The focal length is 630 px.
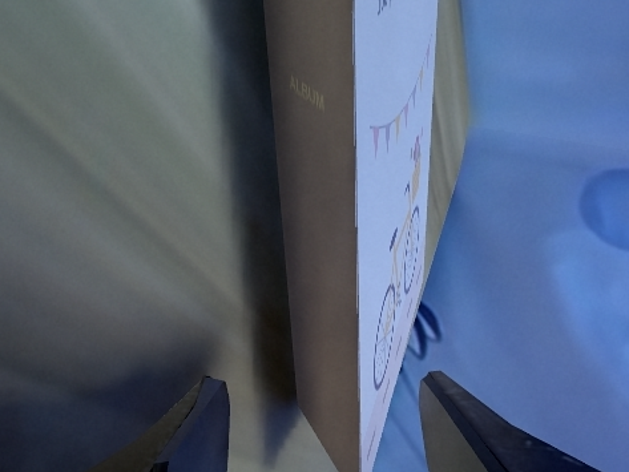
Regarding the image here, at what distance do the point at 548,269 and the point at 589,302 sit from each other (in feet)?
0.105

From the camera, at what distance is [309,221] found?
181 mm

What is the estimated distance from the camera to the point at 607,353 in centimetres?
38.7

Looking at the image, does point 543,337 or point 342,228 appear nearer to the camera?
point 342,228

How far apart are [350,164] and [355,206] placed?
0.010m

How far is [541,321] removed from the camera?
1.329 feet

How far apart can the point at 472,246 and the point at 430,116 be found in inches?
7.67

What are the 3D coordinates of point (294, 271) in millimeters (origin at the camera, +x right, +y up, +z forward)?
(-6, -12, 206)

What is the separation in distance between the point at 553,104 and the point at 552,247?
93 millimetres

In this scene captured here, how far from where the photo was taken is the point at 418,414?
42.1cm

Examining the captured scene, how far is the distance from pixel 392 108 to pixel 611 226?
289 mm

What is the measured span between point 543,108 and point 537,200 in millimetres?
61

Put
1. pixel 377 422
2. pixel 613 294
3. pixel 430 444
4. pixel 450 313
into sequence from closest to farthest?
1. pixel 430 444
2. pixel 377 422
3. pixel 613 294
4. pixel 450 313

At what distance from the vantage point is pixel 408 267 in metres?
0.256

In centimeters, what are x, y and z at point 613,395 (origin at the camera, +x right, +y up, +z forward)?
(17.5, -9.4, 37.7)

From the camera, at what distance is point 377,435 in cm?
22.4

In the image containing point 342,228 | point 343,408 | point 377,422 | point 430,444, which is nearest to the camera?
point 430,444

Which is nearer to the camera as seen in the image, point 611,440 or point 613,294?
point 611,440

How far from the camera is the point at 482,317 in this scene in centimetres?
42.1

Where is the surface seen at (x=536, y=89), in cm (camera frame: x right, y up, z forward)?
(14.1, 9.3, 40.9)

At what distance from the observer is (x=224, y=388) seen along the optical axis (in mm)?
142

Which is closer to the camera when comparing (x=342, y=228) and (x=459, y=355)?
(x=342, y=228)

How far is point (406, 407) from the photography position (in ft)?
1.390
